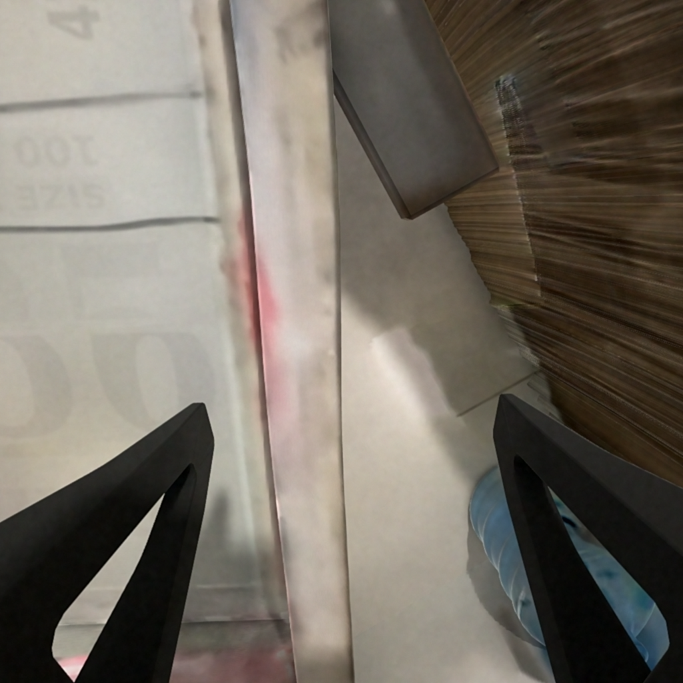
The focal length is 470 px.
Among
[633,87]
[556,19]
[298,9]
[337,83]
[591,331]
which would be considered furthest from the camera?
[591,331]

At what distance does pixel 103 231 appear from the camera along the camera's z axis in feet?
0.656

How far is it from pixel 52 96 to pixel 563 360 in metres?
0.933

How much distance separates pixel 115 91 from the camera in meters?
0.183

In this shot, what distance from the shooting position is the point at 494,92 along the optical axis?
24.24 inches

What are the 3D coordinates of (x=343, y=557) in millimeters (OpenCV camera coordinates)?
(1, 94, 202)

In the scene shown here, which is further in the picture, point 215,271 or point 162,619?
point 215,271

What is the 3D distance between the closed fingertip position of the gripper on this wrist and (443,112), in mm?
122

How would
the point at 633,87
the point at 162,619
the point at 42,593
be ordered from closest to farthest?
the point at 42,593 < the point at 162,619 < the point at 633,87

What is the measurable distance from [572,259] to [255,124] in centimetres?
66.0

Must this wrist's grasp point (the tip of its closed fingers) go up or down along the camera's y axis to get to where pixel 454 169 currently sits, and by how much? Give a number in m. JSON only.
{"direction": "up", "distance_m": 0.084}

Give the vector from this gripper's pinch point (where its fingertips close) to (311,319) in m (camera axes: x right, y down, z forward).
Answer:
(-0.014, -0.027, 0.053)

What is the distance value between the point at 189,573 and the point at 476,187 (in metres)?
0.859

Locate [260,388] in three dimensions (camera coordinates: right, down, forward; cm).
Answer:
(-3.8, 2.2, 22.2)

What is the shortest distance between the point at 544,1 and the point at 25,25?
434 millimetres

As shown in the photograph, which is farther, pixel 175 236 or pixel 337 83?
pixel 175 236

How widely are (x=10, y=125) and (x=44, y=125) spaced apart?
0.045ft

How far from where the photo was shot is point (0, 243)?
202 mm

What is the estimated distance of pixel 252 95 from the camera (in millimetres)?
147

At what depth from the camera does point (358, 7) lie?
0.163 meters

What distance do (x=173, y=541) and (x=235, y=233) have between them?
135 millimetres

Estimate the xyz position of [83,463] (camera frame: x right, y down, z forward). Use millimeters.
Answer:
(-130, 61, 236)

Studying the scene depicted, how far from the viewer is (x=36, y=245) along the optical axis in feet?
0.663

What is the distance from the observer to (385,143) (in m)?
0.175

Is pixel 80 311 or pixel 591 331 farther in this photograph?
pixel 591 331

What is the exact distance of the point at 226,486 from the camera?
0.240 meters

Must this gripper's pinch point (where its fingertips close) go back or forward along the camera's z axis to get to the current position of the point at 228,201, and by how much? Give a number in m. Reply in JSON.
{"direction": "forward", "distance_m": 0.079}
